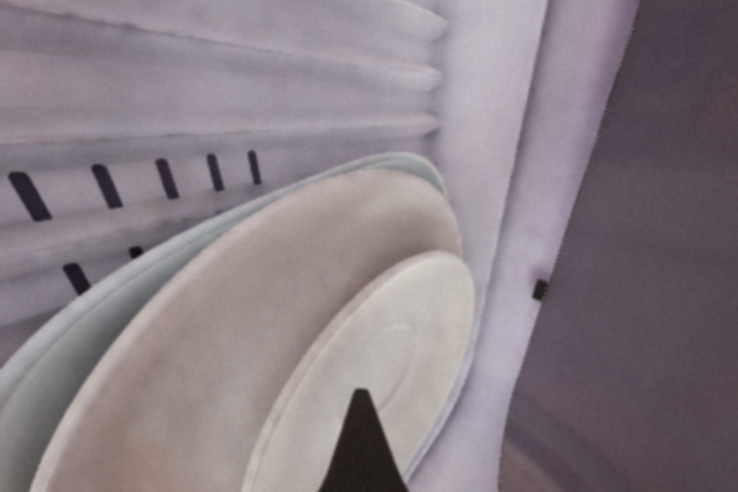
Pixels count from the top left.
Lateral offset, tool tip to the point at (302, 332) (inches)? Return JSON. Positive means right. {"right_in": -0.9}
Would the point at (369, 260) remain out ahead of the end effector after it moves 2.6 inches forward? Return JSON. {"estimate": false}
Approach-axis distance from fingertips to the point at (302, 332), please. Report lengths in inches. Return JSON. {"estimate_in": 0.6}
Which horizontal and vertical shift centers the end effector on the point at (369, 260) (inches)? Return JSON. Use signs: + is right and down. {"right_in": 0.2, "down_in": -1.5}
